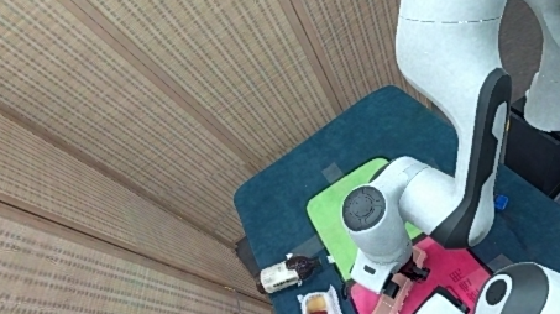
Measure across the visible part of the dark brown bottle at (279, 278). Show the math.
Physical size ≈ 17.2 cm
Endpoints: (258, 291), (312, 258)
Size in the image = √((312 − 258)² + (291 − 258)²) = 63 px
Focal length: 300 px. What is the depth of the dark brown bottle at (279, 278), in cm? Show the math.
Distance = focal length × physical size ÷ size in the image = 300 × 17.2 ÷ 63 = 81.9 cm
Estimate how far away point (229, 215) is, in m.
1.797
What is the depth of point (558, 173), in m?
0.840
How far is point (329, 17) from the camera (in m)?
1.162
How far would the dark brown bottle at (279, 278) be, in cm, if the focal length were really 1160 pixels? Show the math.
Distance = focal length × physical size ÷ size in the image = 1160 × 17.2 ÷ 63 = 316.7 cm
